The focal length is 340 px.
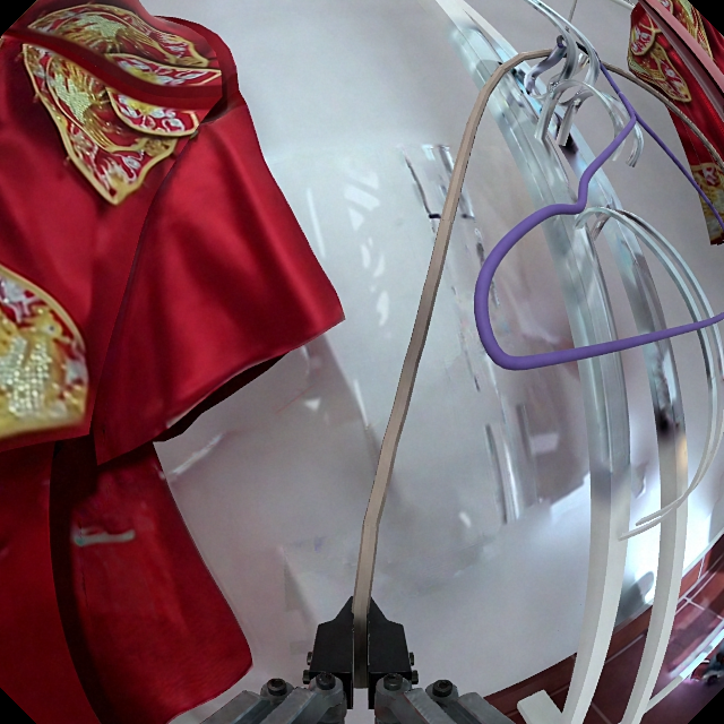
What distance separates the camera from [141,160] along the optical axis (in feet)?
0.792

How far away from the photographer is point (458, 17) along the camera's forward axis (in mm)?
207

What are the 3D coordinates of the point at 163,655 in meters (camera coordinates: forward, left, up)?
(0.275, 0.272, -0.403)

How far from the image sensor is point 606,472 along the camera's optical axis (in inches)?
8.28

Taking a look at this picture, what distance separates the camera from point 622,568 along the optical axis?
208 mm

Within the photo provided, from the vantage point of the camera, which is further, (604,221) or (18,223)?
(604,221)

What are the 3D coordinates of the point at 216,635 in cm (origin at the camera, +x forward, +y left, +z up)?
(34.5, 21.4, -40.2)

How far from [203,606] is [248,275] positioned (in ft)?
1.480

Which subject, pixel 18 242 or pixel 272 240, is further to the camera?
pixel 272 240

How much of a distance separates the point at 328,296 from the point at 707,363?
298mm

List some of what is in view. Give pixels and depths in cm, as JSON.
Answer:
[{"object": "thin cable", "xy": [359, 631], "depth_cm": 9.7}, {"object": "purple hanger", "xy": [566, 358], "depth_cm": 9.7}, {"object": "white clothes rack", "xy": [602, 587], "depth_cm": 20.9}]

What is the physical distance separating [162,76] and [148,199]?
9.18 inches

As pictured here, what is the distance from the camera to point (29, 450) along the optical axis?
12.6 cm

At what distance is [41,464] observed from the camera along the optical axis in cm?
12.8

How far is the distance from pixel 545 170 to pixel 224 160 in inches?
12.13

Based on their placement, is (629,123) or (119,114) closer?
(629,123)

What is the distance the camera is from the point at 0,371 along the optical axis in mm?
101

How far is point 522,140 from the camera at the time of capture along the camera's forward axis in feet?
0.698
